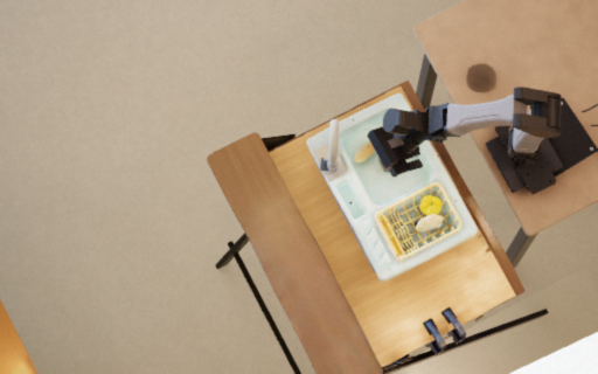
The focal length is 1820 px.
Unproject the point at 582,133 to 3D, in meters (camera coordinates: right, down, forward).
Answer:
(0.695, -0.130, 4.459)

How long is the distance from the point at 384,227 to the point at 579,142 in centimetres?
53.7

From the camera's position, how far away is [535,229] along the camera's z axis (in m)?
4.419

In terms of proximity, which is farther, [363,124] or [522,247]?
[522,247]

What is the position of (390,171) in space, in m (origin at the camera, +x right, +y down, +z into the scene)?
(0.215, -0.037, 4.269)

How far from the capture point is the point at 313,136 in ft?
14.316

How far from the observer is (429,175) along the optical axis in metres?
4.398

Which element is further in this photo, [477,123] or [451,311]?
[451,311]

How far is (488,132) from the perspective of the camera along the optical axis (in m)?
4.472

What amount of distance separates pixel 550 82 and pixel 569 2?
0.212 m

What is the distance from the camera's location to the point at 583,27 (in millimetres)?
4528

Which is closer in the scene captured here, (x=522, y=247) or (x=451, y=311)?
(x=451, y=311)

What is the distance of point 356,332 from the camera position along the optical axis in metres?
4.248

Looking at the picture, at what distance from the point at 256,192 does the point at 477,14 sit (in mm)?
735

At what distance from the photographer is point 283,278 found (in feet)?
14.030

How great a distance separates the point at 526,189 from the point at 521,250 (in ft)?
1.399

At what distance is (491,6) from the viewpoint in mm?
4541
